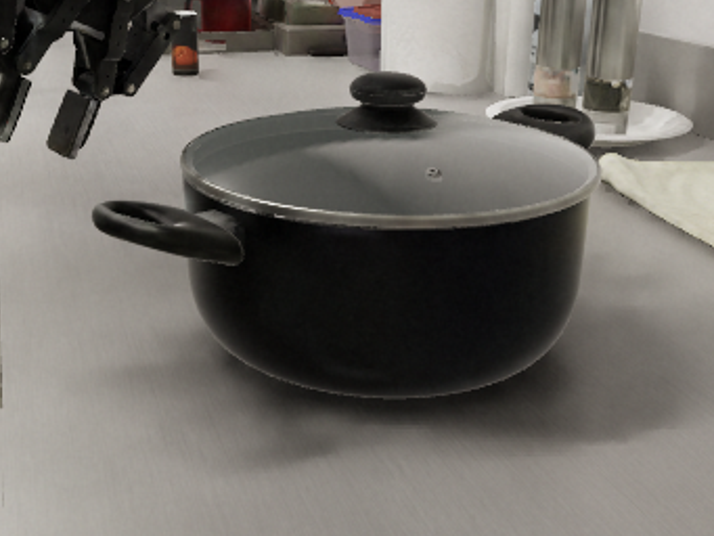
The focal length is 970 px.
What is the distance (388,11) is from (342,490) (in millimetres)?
985

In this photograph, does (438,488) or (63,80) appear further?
(63,80)

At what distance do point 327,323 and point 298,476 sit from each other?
79 mm

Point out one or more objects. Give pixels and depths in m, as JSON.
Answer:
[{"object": "glass pot lid", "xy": [426, 162], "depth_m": 0.511}, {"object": "black cooking pot", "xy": [417, 302], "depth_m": 0.486}]

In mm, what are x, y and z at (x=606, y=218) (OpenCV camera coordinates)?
(211, -43, 834)

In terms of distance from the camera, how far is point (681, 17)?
45.69 inches

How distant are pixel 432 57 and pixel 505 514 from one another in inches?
37.11

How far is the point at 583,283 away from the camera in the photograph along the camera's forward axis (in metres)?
0.696

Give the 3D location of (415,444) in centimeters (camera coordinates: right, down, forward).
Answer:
(2.9, 8.8, 48.9)

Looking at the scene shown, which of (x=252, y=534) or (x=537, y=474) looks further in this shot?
(x=537, y=474)

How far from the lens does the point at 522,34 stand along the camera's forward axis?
1.284 meters

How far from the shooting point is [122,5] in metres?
0.521

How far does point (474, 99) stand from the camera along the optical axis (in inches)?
51.13

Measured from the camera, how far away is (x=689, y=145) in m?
1.084

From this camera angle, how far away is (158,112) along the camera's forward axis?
118.6 centimetres

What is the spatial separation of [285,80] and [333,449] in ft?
3.256

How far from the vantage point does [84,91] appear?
54.7cm

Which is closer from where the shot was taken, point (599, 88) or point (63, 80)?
point (599, 88)
